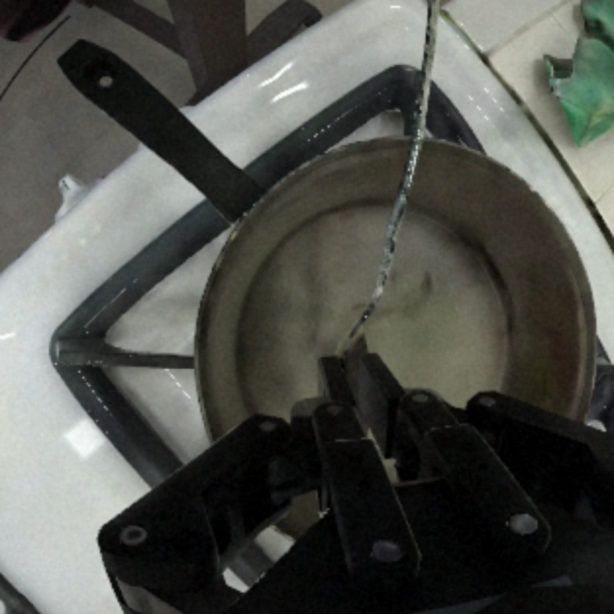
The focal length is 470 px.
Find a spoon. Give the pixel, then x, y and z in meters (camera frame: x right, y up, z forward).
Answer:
[350, 354], at (0.018, -0.019, 0.190)

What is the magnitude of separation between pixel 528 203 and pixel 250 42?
109.2 centimetres

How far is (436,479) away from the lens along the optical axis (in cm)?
9.7

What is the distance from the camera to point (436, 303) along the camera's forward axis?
225 mm

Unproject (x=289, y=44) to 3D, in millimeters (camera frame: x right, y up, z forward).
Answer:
(-7, 149, 240)

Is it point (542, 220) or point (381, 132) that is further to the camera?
point (381, 132)

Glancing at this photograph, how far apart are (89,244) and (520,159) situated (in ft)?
0.838

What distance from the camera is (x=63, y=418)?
0.235 meters

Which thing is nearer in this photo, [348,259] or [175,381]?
[348,259]

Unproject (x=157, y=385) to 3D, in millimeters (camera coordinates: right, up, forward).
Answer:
(-86, -45, 260)

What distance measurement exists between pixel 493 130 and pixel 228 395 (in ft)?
0.711

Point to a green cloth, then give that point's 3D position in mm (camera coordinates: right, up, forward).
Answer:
(587, 81), at (155, 122, 207)

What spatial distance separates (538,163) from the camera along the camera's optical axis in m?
0.259

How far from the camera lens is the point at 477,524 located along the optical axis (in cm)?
7.6

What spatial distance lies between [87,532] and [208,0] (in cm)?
75.4

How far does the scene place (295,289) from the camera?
0.216 m

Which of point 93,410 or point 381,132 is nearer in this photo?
point 93,410

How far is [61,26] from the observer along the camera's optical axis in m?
1.084

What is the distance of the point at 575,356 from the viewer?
181mm
